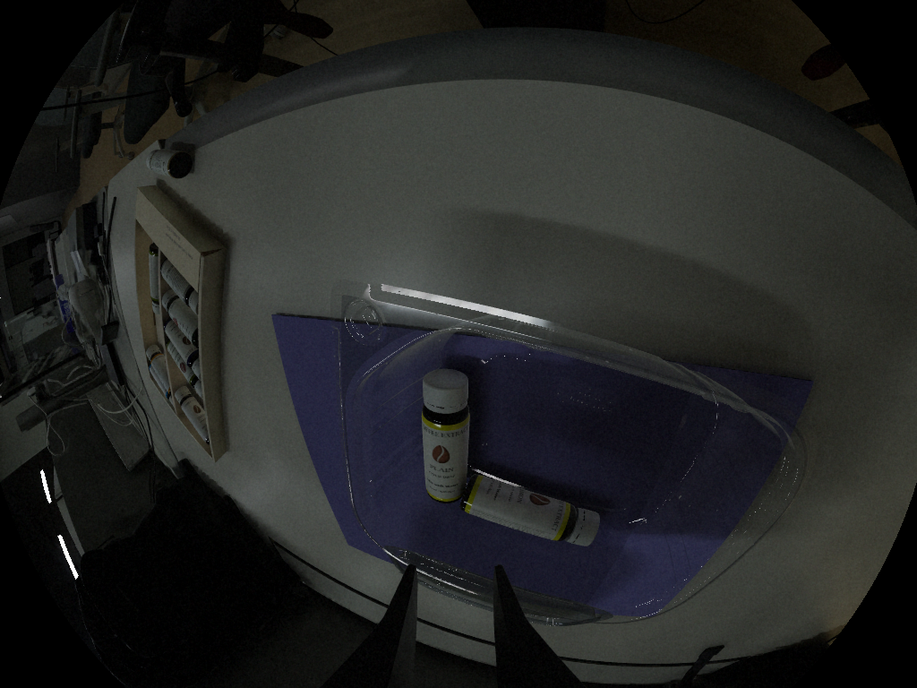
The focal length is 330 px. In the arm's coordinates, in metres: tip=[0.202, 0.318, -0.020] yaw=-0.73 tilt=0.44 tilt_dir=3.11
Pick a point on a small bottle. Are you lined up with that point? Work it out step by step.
Small bottle: pixel (451, 486)
Where the gripper would land: (505, 450)
Gap right in the image ≈ -0.023 m
Gap up in the image ≈ -0.015 m
Image right, in the arm's axes = (cos(yaw), sin(yaw)) = (cos(-0.73), sin(-0.73)) = (0.745, -0.667)
Image up, in the arm's axes = (-sin(yaw), cos(yaw)) = (0.667, 0.745)
Move = gap right * image right + gap up * image up = -0.023 * (0.745, -0.667) + (-0.015) * (0.667, 0.745) = (-0.027, 0.004) m
Goal = tip + move = (0.202, 0.318) + (-0.027, 0.004) = (0.175, 0.322) m
Distance to move = sqrt((-0.027)^2 + 0.004^2) = 0.027 m
Lined up (within 0.02 m)? 0.027 >= 0.02, so no
